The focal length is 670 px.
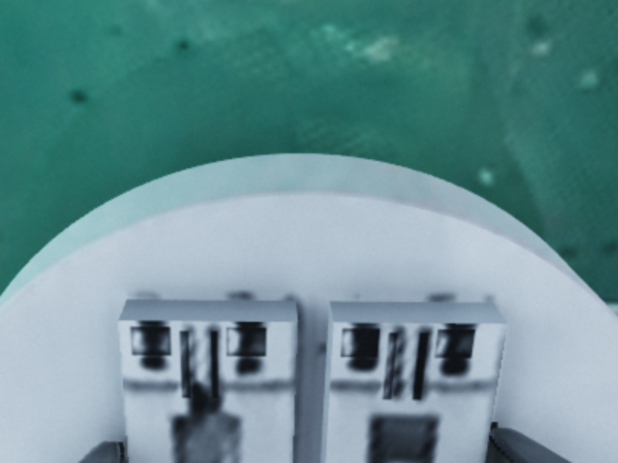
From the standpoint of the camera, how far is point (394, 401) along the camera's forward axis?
0.080 m

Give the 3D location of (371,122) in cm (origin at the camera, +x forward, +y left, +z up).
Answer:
(12.8, -1.2, 2.1)

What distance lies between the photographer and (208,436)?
0.264 feet

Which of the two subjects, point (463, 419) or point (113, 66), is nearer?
point (463, 419)

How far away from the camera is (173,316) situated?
0.075m

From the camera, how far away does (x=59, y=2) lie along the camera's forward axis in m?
0.117

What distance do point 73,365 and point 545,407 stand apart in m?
0.060

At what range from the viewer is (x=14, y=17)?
11.8 cm

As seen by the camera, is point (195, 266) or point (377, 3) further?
point (377, 3)

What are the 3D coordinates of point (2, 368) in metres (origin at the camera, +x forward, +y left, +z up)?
(0.081, 0.038, -0.017)

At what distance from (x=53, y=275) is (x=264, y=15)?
6.5 centimetres

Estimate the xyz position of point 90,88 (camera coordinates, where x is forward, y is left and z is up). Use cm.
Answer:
(12.4, 4.1, 2.7)

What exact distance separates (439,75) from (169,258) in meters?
0.070

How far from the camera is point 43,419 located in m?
0.084

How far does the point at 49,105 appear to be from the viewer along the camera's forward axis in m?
0.125

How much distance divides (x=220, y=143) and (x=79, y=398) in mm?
60

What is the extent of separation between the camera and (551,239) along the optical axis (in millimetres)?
138

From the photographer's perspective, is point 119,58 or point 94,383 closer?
point 94,383

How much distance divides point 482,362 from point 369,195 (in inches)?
0.91

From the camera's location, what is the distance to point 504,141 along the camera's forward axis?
13.0 cm

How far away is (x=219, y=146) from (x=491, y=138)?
5.2 cm
